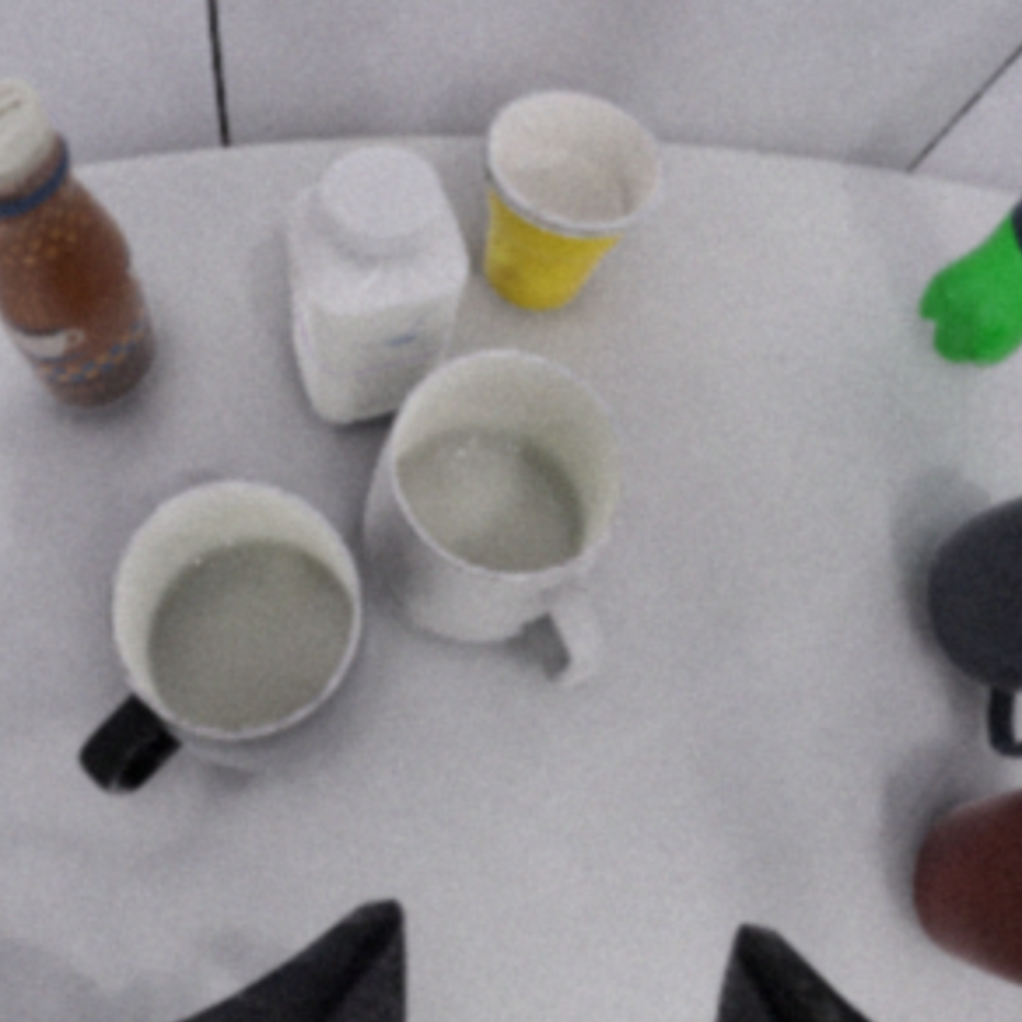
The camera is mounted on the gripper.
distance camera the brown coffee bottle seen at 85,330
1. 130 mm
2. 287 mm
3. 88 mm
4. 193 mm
2
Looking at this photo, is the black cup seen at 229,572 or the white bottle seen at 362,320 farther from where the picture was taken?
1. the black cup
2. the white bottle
1
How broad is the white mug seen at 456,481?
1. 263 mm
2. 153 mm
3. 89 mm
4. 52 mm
3
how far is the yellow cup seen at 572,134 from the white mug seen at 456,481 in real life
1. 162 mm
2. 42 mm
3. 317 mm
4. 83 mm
1
